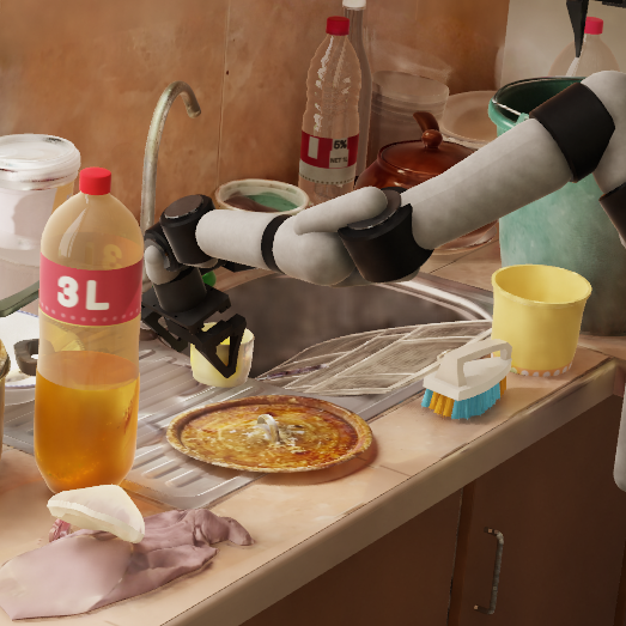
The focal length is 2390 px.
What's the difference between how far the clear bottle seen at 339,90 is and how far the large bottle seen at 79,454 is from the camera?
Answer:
0.86 m
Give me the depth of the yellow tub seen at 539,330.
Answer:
2.92 m
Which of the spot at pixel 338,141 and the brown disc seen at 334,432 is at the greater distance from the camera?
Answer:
the spot at pixel 338,141
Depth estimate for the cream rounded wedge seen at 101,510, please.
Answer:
2.35 m
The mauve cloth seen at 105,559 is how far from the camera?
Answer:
2.38 m
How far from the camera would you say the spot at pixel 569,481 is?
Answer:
3.13 m
